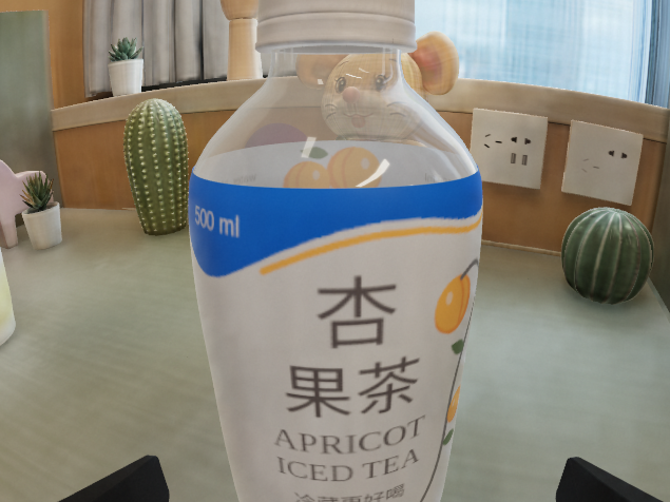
Prompt: How far is point (632, 233) from where the fingertips are?
Response: 15.8 inches.

